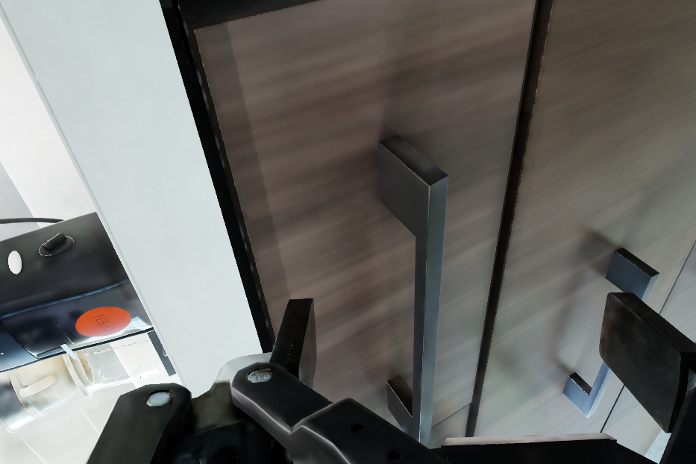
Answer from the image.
Question: how much do we translate the arm in the plane normal to the approach direction to target the spot at pixel (320, 59)
(A) 42 mm to the left, 76 mm down
(B) 42 mm to the right, 76 mm up
(C) 42 mm to the left, 76 mm up
(D) 42 mm to the right, 76 mm down
Answer: C

Question: What's the straight-line gap from fingertip to the spot at pixel (531, 383)?
(A) 200 mm
(B) 748 mm
(C) 1447 mm
(D) 387 mm
Answer: D

Question: if the hand moves 20 mm straight ahead, does it still fall short of the spot at pixel (320, 59)
(A) No
(B) Yes
Answer: B

Question: How far to go forward till I'm level with the spot at pixel (441, 112)?
(A) 97 mm
(B) 65 mm
(C) 144 mm
(D) 44 mm
Answer: A

Question: camera image wise should i go up or down to be aiming at the spot at pixel (441, 112)
(A) up
(B) down
Answer: A

